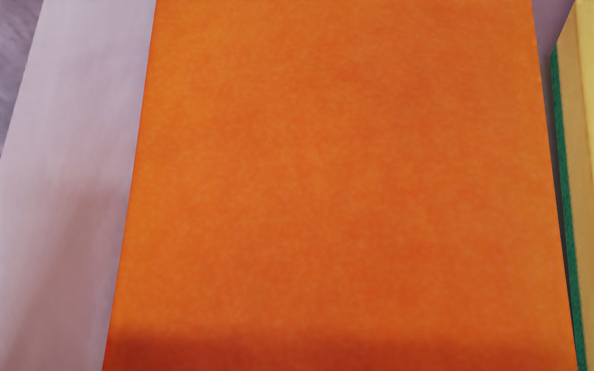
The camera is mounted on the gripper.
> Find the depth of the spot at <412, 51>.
~10.9 cm
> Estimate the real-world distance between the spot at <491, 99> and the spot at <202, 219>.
~5.2 cm
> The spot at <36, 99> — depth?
~15.9 cm
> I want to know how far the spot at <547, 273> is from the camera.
~9.2 cm
